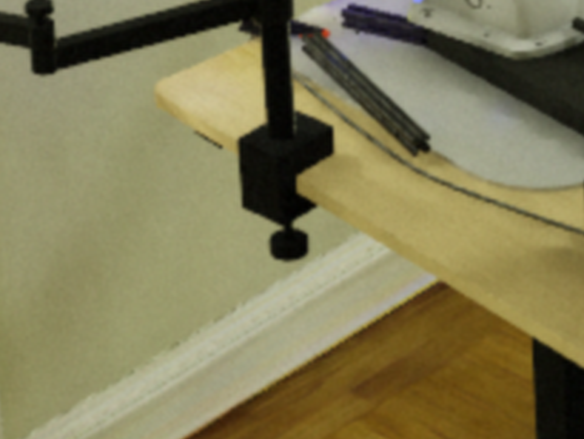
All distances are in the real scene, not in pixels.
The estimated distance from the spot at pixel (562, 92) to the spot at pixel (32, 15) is 0.6 metres.
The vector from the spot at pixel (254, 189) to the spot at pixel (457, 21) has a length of 0.3 metres.
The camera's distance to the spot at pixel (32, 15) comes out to 4.0 metres.
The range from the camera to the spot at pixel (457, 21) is 4.3 metres.
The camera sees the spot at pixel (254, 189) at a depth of 4.2 metres.
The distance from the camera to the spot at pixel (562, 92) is 4.2 metres.
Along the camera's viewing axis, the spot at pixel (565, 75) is 4.3 metres out.
